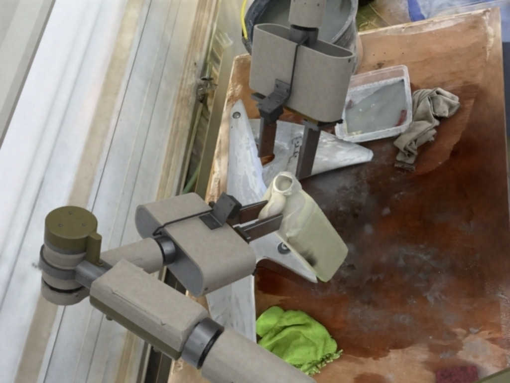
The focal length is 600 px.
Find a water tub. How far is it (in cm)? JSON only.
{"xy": [369, 113], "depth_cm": 140.1}
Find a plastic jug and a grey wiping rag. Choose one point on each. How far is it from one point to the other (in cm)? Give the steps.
Plastic jug: pixel (325, 246), depth ~ 91.6 cm
Grey wiping rag: pixel (423, 129), depth ~ 130.8 cm
Gap in the image plane ~ 34.0 cm
Depth gap = 130.8 - 91.6 = 39.2 cm
Total distance = sqrt(gap in the image plane**2 + depth gap**2) = sqrt(34.0**2 + 39.2**2) = 51.9 cm
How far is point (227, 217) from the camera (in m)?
0.751
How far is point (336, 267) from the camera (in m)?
0.975
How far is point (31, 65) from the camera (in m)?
1.194
